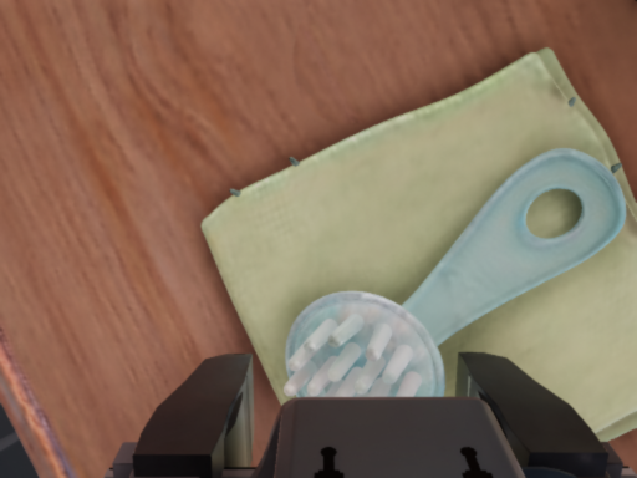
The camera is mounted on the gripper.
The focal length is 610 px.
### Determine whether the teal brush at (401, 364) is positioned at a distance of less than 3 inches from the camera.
no

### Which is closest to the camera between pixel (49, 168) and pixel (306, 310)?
pixel (306, 310)

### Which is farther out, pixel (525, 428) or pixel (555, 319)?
pixel (555, 319)

